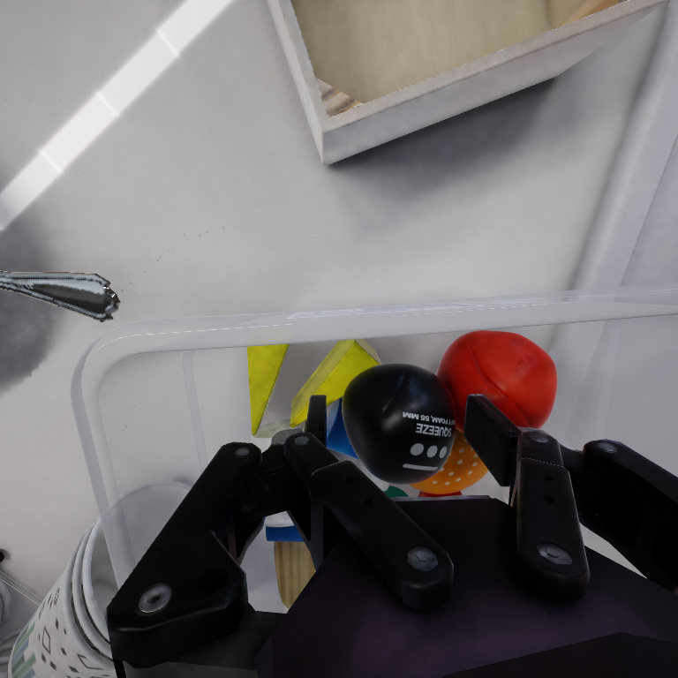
Exercise: find the lateral displacement from the fingertips to the yellow toy wedge at 267,361.
Options: left by 6.2 centimeters | right by 6.2 centimeters
Answer: left by 6.2 centimeters
Give the vertical distance between the gripper's pointing direction and the yellow toy wedge at 267,361 in the hand-mounted camera view.
Answer: Up by 1.5 centimeters
Should the gripper go up or down in the onboard camera view so it's aimed squarely at the spot at pixel 358,56?
Options: down | up
Answer: up
Checking alignment with the spot at pixel 259,272: does the arm go left or right?
Options: right | left
Answer: left
In the photo, does the spot at pixel 358,56 appear to the left of the hand?
Options: Yes | No
Answer: Yes
